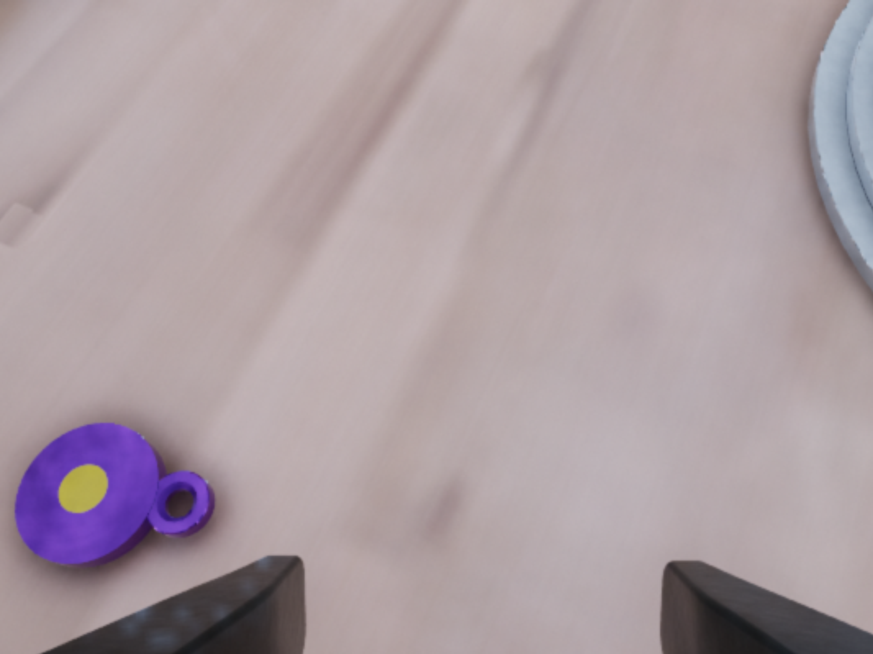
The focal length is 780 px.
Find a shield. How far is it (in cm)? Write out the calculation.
Location: (107, 477)
Edges: (87, 424), (129, 551)
Apparent span = sqrt((129 - 87)**2 + (551 - 424)**2) = 134 px
Real span ~ 3.8 cm
Distance = focal length * real span / apparent span = 780 * 3.8 / 134 = 22.1 cm
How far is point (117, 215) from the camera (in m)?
0.258
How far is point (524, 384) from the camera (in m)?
0.224
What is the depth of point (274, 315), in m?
0.238
